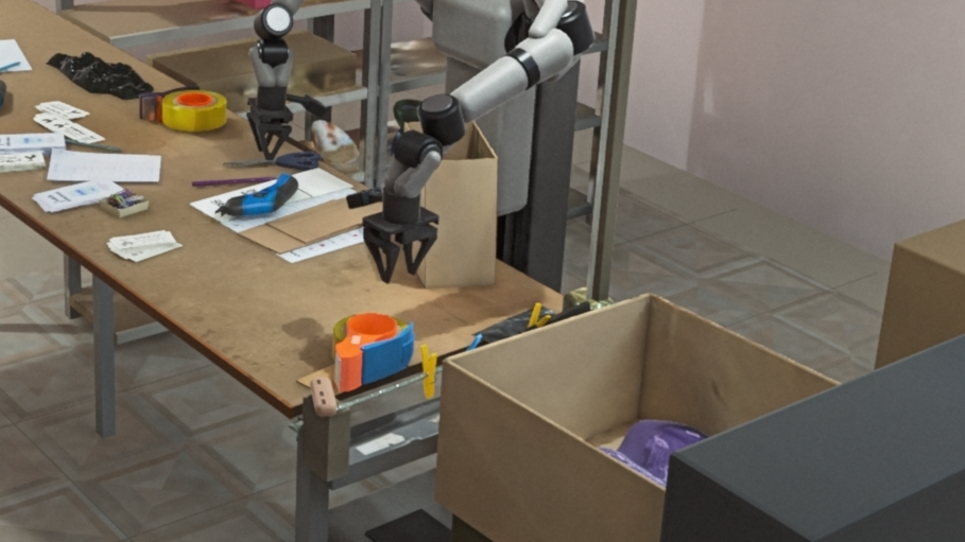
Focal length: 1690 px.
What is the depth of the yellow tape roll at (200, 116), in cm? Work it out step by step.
Real span ≈ 18.2 cm
Edge pixels: (139, 108), (225, 108)
Span in pixels = 225 − 139 = 86 px
Depth = focal length × real span ÷ span in pixels = 1690 × 18.2 ÷ 86 = 357.7 cm
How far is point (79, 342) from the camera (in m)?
4.506
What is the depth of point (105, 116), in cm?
349.2
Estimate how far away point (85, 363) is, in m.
4.400
